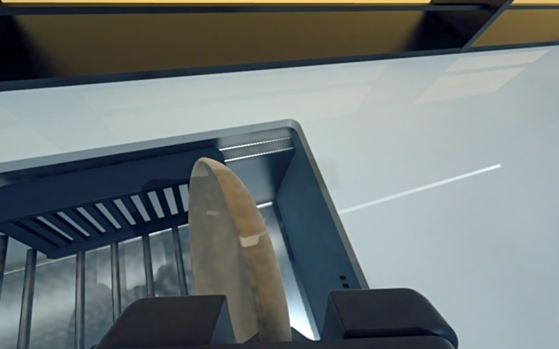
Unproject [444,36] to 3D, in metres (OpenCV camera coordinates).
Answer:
(0.274, -0.231, 0.372)

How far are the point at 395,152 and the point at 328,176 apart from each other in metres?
0.092

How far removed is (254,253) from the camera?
0.097 m

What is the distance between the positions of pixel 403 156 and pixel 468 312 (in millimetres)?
157

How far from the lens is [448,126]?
0.959 ft

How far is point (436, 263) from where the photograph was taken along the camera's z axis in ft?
0.683

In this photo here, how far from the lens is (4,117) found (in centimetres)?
20.2

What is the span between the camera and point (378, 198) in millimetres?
228

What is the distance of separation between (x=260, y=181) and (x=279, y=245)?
14.0 cm

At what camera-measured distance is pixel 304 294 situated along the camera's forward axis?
1.272 ft

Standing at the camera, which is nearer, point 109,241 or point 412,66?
point 109,241

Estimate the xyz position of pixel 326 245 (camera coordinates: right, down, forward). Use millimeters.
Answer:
(55, 82, 260)

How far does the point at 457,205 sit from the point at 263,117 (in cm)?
23.1

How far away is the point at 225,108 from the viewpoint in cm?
24.7

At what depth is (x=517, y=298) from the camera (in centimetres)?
20.6

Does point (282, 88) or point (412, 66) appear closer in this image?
point (282, 88)

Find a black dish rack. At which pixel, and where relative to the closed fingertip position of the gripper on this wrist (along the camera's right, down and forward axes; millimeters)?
(149, 171), offset (-136, -101, 100)

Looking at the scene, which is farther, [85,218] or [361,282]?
[85,218]
